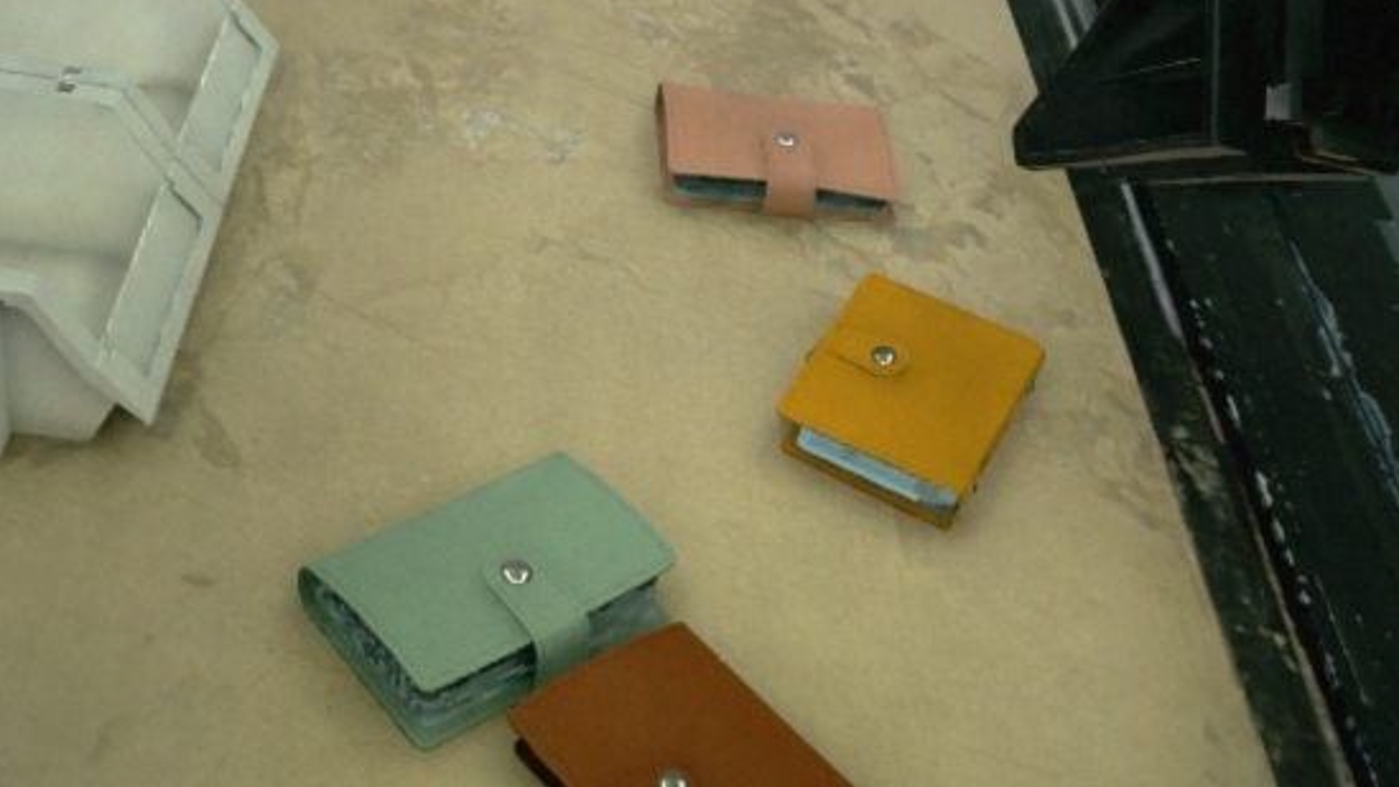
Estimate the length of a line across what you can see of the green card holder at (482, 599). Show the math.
True size ~ 10.9 cm
Opposite edges: (349, 667), (639, 514)
Size in the image = sqrt((639 - 349)**2 + (667 - 514)**2) = 328 px
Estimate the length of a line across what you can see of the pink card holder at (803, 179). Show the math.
True size ~ 11.1 cm
Opposite edges: (657, 142), (896, 170)
Size in the image = sqrt((896 - 657)**2 + (170 - 142)**2) = 241 px
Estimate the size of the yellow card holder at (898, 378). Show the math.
True size ~ 8.2 cm
Opposite edges: (813, 348), (1001, 442)
Size in the image = sqrt((1001 - 813)**2 + (442 - 348)**2) = 210 px
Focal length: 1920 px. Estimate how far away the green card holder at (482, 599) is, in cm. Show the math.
Distance = focal length * true size / size in the image = 1920 * 10.9 / 328 = 63.8 cm
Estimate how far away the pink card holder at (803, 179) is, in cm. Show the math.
Distance = focal length * true size / size in the image = 1920 * 11.1 / 241 = 88.4 cm
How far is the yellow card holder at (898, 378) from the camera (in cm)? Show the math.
Distance = focal length * true size / size in the image = 1920 * 8.2 / 210 = 75.0 cm
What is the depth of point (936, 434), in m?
0.733
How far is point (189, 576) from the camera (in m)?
0.646
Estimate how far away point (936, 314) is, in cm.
79.0
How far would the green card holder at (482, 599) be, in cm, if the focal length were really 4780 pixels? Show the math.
Distance = focal length * true size / size in the image = 4780 * 10.9 / 328 = 158.8 cm
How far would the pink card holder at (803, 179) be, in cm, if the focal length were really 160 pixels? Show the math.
Distance = focal length * true size / size in the image = 160 * 11.1 / 241 = 7.4 cm
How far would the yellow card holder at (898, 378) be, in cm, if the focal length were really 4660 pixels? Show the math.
Distance = focal length * true size / size in the image = 4660 * 8.2 / 210 = 182.0 cm
